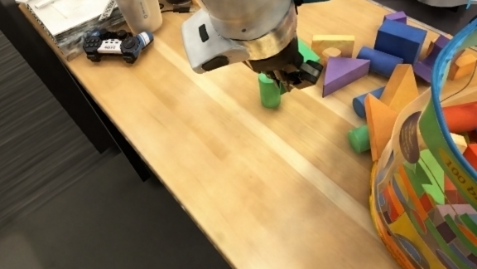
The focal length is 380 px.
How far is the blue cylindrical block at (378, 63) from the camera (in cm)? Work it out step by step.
Real size ~ 3.8 cm
Edges: (375, 72), (382, 52)
Size in pixels = sqrt((382 - 375)**2 + (72 - 52)**2) = 21 px
Depth = focal length * real size / size in pixels = 380 * 3.8 / 21 = 68.8 cm
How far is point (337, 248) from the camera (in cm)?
54.3
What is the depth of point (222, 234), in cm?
58.3
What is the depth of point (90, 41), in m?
0.856
